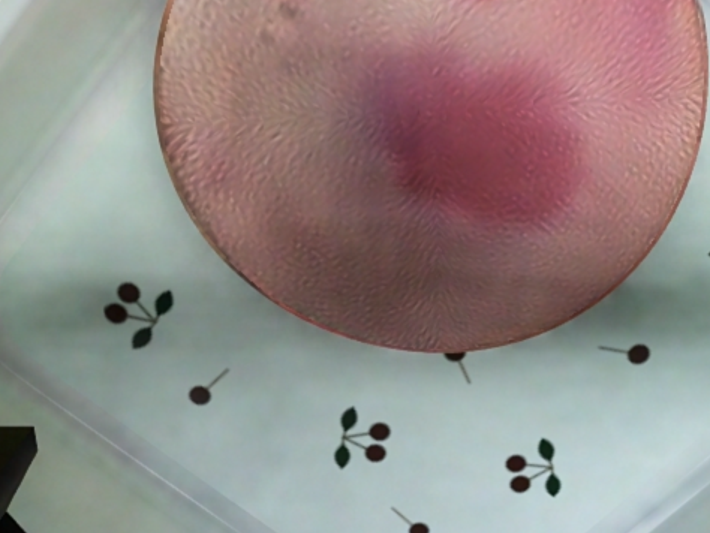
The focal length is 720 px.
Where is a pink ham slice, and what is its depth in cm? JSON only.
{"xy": [523, 98], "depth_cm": 11.0}
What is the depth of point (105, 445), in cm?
13.3
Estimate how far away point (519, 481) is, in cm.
13.7
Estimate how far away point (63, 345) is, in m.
0.128
